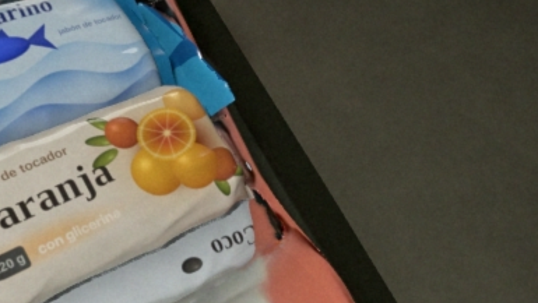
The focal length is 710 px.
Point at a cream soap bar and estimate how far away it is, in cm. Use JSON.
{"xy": [6, 211], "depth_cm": 23.5}
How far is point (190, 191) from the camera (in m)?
0.26
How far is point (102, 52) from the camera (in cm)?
29.1
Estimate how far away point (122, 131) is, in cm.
26.1
